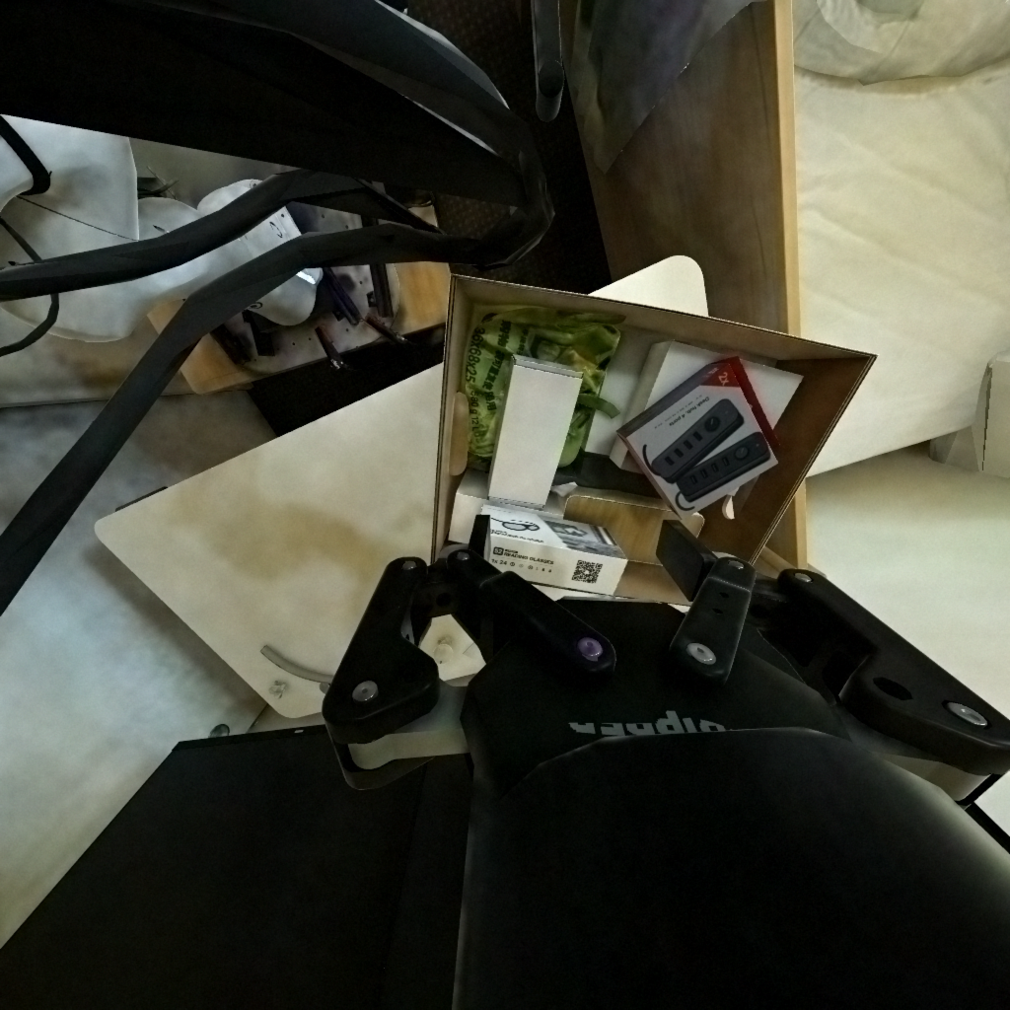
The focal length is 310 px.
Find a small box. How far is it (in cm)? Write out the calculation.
Pixel: (529, 441)
Edges: (519, 504), (548, 361)
Size in the image = √((548 - 519)² + (504 - 361)²) = 146 px
Physical size ≈ 17.4 cm
Distance from the camera = focal length × physical size / size in the image = 310 × 17.4 / 146 = 36.9 cm
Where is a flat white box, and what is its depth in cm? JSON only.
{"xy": [677, 360], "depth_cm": 32.9}
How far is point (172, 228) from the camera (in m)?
0.399
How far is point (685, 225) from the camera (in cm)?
58.8
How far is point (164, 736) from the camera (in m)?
0.842
